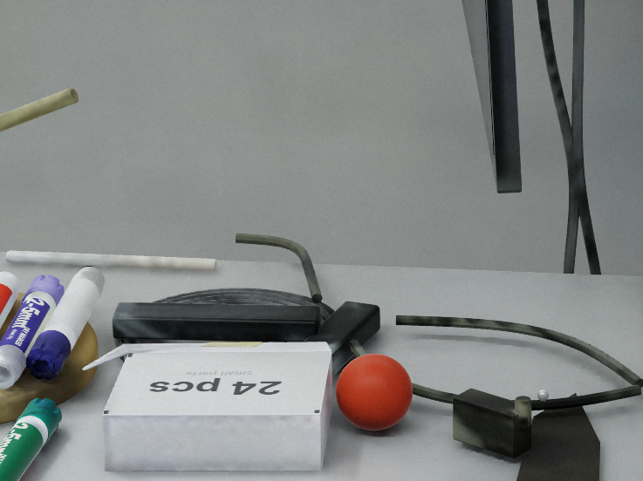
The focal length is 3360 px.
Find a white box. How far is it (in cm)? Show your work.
Pixel: (192, 409)
Opposite edges: (104, 407), (332, 406)
Size in pixels = sqrt((332 - 104)^2 + (407 - 406)^2) = 228 px
Real size ≈ 11.8 cm
Depth = focal length * real size / size in pixels = 3360 * 11.8 / 228 = 173.9 cm
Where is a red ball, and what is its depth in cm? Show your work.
Pixel: (372, 398)
Opposite edges: (335, 392), (412, 392)
Size in pixels = 412 - 335 = 77 px
Real size ≈ 3.9 cm
Depth = focal length * real size / size in pixels = 3360 * 3.9 / 77 = 170.2 cm
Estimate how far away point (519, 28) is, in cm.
247.2
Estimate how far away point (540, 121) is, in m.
2.496
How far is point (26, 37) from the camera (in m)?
2.542
